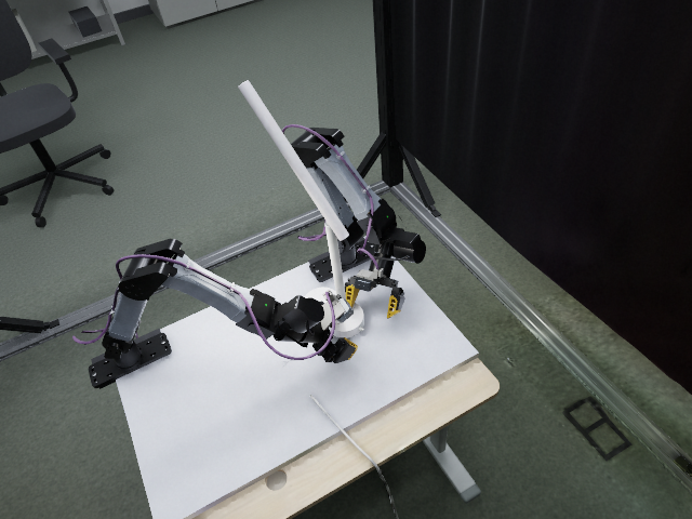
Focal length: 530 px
The white desk lamp at (x=332, y=229) lies at a distance from the surface at (x=427, y=378) of about 43 cm.
The depth of the surface at (x=571, y=309) minus the depth of the white desk lamp at (x=332, y=229) comes out to 101 cm.
The surface at (x=466, y=301) sits 218 cm from the camera.
Seen from the camera, the surface at (x=612, y=436) lies at a depth of 175 cm.
The surface at (x=589, y=396) is at a depth of 186 cm.
